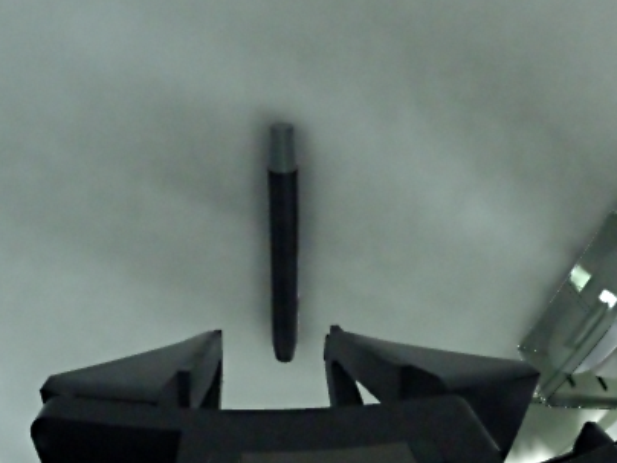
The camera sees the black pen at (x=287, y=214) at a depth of 16.5 cm.
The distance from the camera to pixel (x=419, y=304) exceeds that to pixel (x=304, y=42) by 7.1 cm.
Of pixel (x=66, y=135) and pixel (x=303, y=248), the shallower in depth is pixel (x=66, y=135).
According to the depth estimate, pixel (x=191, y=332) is 20.9 cm from the camera.
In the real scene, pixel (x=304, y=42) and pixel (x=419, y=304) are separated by 14.6 cm, point to point.
